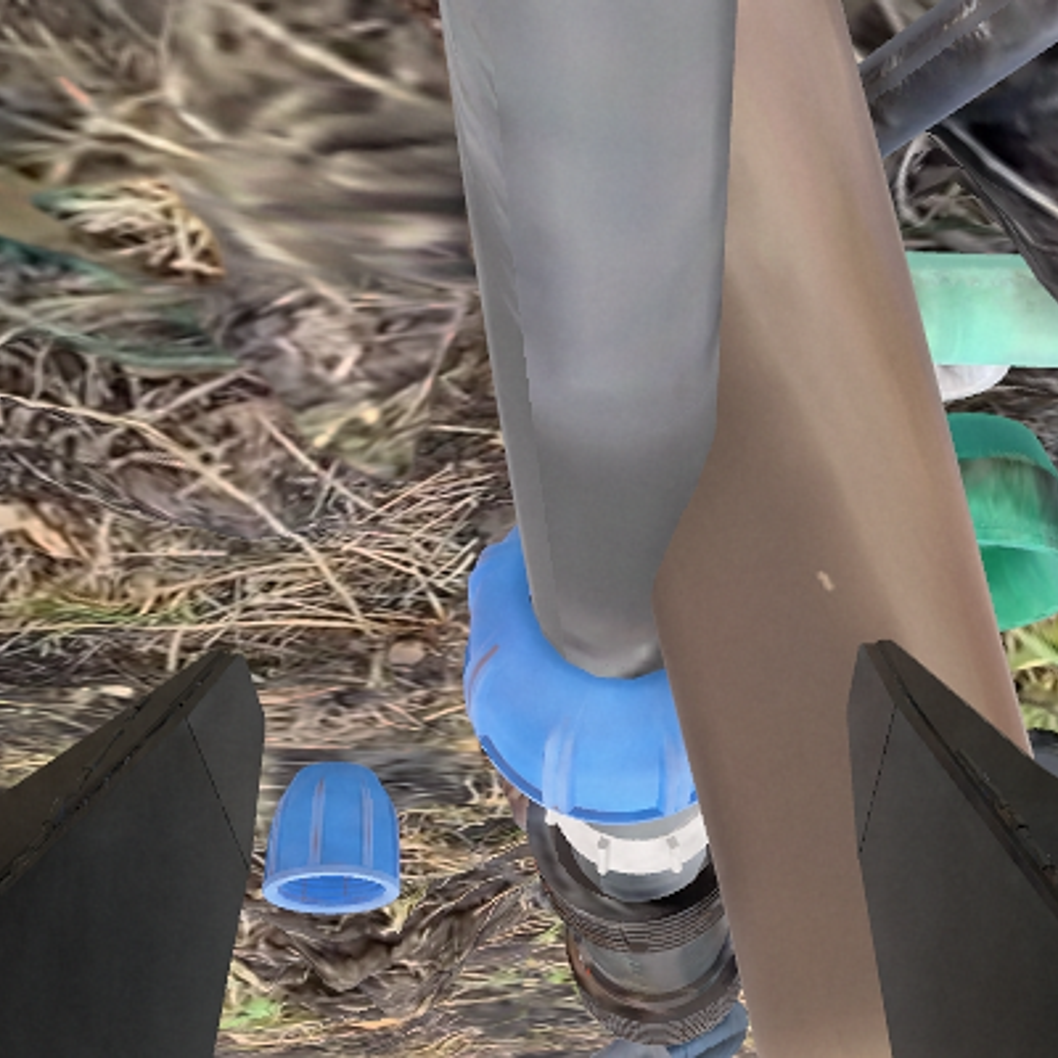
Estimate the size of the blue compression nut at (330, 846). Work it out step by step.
Physical size ≈ 6.5 cm
Opposite edges: (330, 761), (330, 912)
Size in the image = 912 - 761 = 151 px
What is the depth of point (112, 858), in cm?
11.1
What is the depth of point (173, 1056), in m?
0.12
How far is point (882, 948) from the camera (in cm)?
13.8
